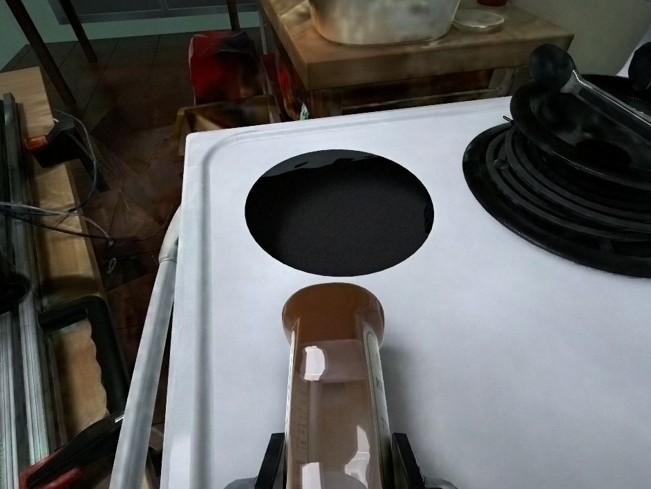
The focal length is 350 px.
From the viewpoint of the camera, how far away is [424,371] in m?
0.226

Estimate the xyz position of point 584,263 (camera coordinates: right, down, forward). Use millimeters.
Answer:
(208, 16, 280)

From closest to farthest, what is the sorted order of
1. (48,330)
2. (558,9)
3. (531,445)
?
(531,445)
(48,330)
(558,9)

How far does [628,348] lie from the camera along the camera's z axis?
0.234 m

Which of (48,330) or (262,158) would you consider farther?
(48,330)

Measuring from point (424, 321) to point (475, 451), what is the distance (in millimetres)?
84

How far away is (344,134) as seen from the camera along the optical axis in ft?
1.371

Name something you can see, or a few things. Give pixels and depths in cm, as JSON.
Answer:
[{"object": "light grey bar", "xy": [164, 290], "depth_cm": 34.9}, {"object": "white dish", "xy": [473, 19], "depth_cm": 69.6}]

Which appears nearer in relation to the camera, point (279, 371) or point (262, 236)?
point (279, 371)

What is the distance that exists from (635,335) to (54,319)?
553mm

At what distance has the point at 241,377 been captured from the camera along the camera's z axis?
0.730 feet

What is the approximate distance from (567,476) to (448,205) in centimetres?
21.8

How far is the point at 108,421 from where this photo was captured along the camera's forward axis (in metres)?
0.303

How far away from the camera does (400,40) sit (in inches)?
23.88

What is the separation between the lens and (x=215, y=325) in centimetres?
24.7

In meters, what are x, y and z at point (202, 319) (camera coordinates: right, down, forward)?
(-0.085, 0.052, 0.246)

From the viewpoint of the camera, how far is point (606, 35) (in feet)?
1.959

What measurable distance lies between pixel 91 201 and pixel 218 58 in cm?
124.1
